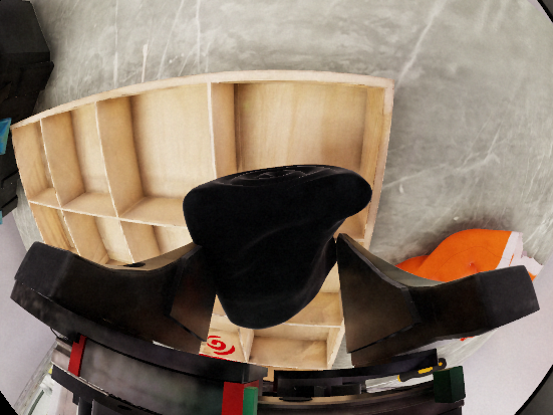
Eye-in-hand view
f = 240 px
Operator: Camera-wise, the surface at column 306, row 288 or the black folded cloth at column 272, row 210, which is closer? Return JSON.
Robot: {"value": "black folded cloth at column 272, row 210"}
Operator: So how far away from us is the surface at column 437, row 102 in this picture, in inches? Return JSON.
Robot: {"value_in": 6.2}
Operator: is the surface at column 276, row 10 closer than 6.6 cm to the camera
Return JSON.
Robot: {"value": false}
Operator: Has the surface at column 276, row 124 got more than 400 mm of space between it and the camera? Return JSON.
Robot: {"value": false}
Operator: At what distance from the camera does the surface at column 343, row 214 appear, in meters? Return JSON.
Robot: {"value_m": 0.101}
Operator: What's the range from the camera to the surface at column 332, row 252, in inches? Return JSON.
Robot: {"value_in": 6.3}
